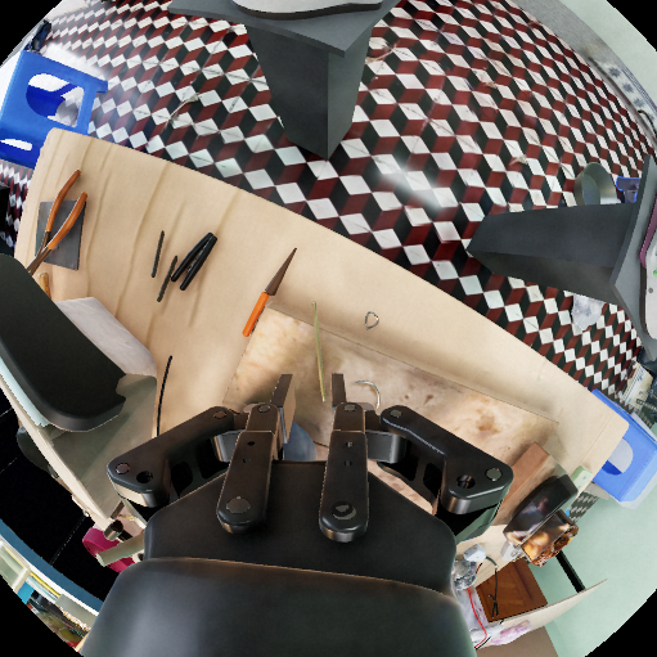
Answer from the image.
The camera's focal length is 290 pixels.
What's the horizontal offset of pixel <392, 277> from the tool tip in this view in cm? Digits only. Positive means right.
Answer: 6.1
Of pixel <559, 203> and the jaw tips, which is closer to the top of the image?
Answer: pixel <559, 203>
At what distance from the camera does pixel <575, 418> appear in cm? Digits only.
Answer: 28.1
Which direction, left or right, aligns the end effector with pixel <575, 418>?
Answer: right
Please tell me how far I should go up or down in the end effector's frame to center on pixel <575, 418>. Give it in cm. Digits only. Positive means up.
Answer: -11.9
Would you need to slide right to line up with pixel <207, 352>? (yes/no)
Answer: no
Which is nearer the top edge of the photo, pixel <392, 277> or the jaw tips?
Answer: pixel <392, 277>
